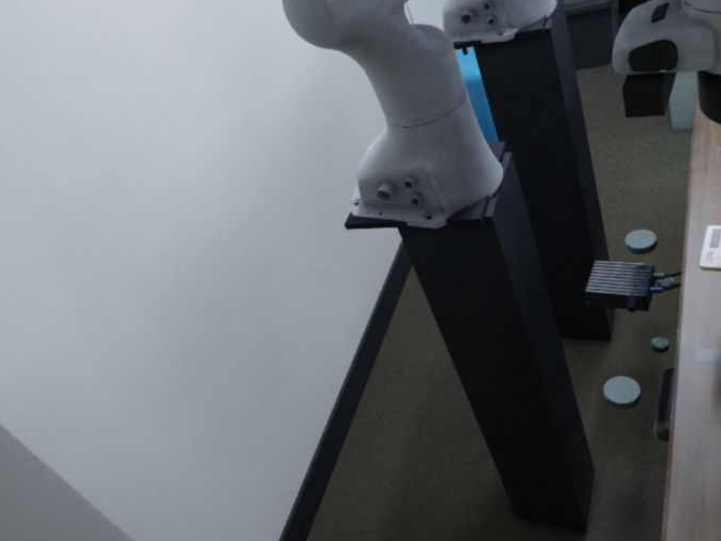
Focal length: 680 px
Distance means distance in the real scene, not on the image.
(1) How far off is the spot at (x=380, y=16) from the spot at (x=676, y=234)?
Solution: They're about 1.48 m apart.
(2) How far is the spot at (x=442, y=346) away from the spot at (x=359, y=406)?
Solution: roughly 0.29 m
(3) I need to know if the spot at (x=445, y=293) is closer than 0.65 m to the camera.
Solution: nope
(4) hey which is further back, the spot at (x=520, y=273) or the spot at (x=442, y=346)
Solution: The farther one is the spot at (x=442, y=346).
